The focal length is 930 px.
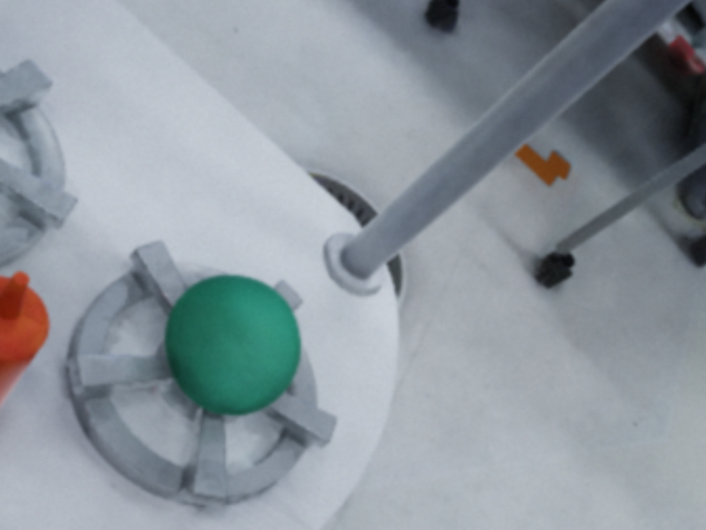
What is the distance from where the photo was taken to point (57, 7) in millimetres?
560

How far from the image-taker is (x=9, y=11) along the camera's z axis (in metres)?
0.54

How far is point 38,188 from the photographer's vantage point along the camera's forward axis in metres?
0.46

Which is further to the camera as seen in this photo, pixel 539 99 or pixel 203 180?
pixel 203 180

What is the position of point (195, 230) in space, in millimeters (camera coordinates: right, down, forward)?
(-88, -18, 532)

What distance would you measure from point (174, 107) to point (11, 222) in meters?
0.14

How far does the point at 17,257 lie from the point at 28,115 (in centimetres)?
8.0

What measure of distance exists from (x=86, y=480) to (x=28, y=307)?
0.11 meters

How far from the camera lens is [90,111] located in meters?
0.54

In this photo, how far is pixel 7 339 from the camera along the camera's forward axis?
1.115ft

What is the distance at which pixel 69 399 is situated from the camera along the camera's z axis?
441 millimetres

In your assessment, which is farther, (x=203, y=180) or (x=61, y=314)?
(x=203, y=180)

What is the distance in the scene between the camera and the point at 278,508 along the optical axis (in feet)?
1.54

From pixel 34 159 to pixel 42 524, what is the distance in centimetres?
18.9

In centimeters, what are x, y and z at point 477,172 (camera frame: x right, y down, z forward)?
(6.6, -4.8, 49.2)

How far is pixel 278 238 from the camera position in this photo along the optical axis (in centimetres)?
56.3
